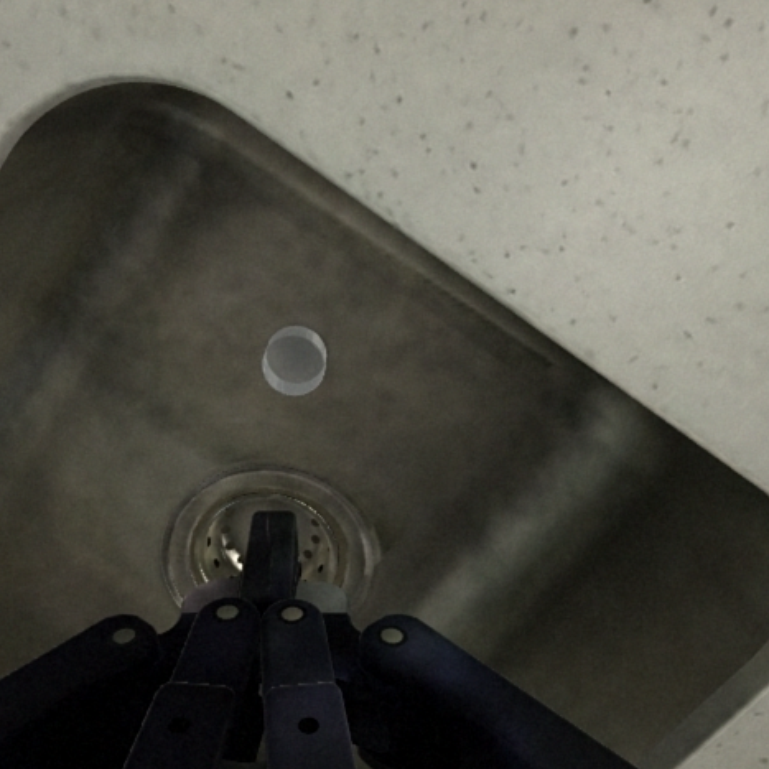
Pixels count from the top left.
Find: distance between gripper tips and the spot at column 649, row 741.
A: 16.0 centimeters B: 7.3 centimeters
A
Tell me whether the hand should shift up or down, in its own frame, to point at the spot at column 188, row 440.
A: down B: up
A
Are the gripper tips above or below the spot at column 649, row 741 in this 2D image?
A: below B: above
B
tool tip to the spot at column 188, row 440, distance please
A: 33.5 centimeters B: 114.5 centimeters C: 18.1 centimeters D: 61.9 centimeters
C
